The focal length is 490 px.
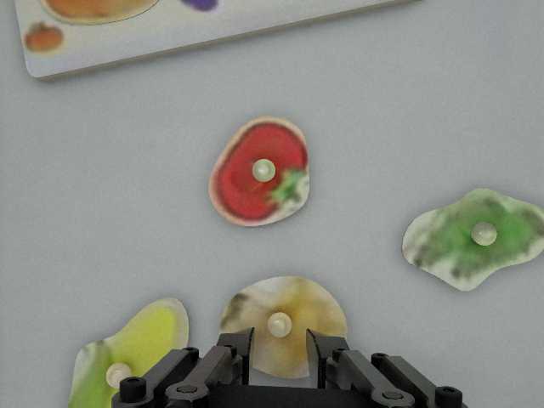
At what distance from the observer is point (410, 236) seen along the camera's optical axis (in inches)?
9.94

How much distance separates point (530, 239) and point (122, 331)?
212 millimetres

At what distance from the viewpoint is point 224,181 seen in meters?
0.256

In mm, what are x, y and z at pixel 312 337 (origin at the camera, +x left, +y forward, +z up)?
(-16, 201, -54)

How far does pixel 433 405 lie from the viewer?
0.120m

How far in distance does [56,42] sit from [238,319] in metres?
0.174

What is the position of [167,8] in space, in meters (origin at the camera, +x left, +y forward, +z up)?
(0.056, 0.265, 0.105)

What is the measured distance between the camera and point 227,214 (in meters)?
0.253

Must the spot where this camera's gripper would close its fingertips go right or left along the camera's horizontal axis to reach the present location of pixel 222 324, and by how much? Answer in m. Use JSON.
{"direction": "left", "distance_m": 0.029}

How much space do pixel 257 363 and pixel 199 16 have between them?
183 mm

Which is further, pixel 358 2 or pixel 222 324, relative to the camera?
pixel 358 2

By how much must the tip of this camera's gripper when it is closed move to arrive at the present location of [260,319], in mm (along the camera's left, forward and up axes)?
(10, 11, 5)

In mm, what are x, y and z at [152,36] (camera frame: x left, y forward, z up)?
(64, 263, 90)

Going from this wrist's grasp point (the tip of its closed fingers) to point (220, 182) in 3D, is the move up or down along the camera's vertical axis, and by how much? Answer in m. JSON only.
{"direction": "up", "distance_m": 0.074}

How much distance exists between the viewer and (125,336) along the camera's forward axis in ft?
0.803

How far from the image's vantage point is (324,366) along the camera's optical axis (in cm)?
17.5

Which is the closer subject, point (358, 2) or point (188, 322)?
point (188, 322)

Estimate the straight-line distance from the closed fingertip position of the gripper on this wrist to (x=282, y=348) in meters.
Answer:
0.013

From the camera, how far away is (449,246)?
0.827 ft

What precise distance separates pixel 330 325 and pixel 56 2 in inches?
8.78

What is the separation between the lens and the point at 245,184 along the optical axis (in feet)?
0.839

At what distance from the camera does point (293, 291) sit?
0.815 feet

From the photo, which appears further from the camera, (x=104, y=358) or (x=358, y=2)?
(x=358, y=2)

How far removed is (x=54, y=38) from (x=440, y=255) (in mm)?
232

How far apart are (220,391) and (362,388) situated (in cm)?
4.0
